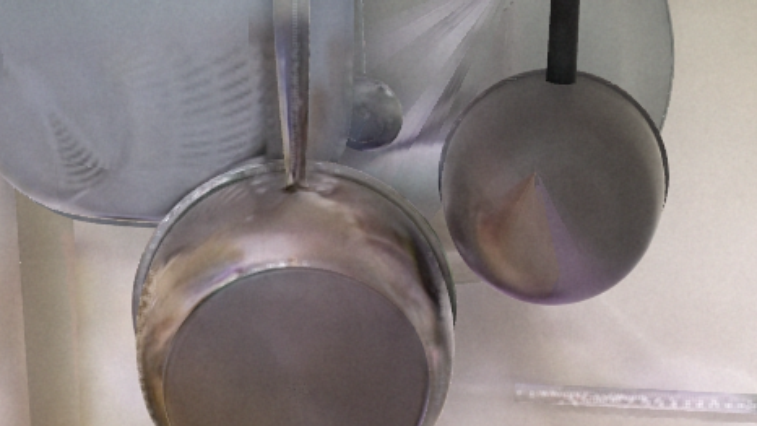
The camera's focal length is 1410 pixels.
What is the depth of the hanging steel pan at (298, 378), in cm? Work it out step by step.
Actual size ≈ 15.5 cm
Edges: (180, 200), (454, 343)
Apparent size = √((454 - 180)² + (343 - 200)²) = 309 px
Depth = focal length × actual size / apparent size = 1410 × 15.5 / 309 = 70.7 cm
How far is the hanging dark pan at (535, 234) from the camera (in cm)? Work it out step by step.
Actual size ≈ 11.8 cm
Edges: (477, 276), (626, 92)
Apparent size = √((626 - 477)² + (276 - 92)²) = 237 px
Depth = focal length × actual size / apparent size = 1410 × 11.8 / 237 = 70.2 cm
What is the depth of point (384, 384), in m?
0.657
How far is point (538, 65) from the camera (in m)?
0.766
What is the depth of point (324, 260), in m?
0.634
